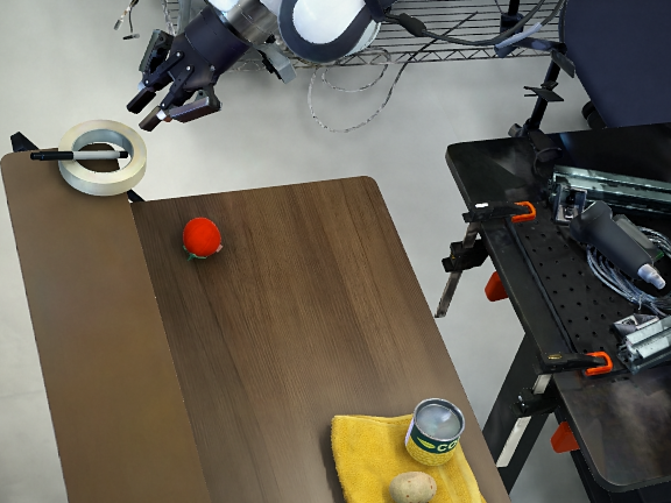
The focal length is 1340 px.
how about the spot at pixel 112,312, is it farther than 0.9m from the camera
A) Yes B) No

A)

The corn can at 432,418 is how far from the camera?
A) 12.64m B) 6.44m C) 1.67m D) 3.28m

C)

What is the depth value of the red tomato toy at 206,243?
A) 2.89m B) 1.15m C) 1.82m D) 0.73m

C)

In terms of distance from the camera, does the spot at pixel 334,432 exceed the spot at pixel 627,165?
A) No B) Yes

A)

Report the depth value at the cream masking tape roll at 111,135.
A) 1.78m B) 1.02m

A)

